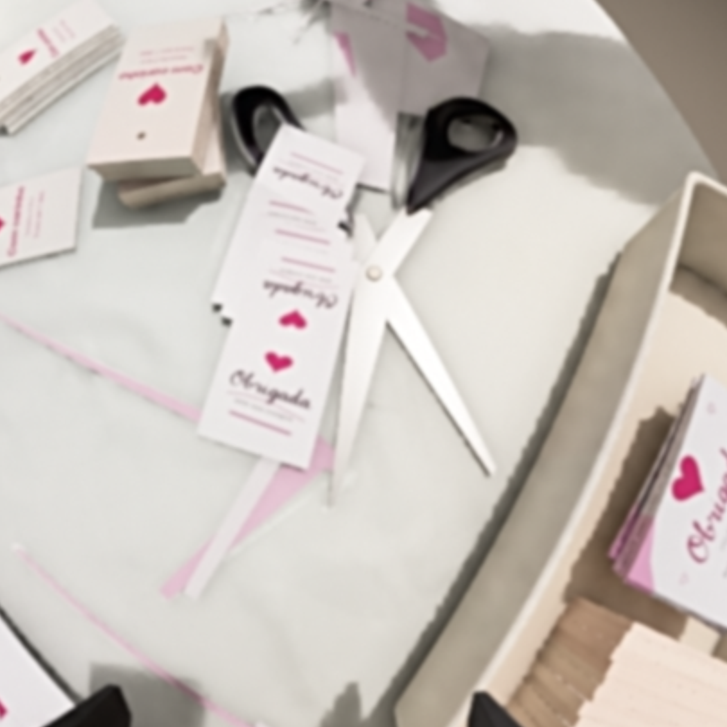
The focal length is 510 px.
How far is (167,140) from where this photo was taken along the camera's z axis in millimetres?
184

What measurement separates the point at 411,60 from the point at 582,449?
0.216m

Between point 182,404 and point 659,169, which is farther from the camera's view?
point 659,169

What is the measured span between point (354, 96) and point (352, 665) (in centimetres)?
26.2

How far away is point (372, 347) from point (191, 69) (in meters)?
0.149

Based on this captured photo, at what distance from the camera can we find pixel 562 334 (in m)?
0.216

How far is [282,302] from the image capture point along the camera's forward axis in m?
0.203

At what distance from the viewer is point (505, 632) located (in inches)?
5.16

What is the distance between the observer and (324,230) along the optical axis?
0.683ft

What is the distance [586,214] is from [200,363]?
0.195 meters

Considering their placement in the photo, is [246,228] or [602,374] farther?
[246,228]

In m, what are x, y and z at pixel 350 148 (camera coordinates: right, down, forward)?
(-0.005, -0.102, 0.227)

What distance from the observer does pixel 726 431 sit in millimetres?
161

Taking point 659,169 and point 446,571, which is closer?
point 446,571

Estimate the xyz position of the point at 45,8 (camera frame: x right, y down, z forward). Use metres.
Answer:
(-0.225, -0.254, 0.251)

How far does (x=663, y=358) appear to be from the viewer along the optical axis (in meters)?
0.208

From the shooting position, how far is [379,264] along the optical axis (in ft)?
0.697

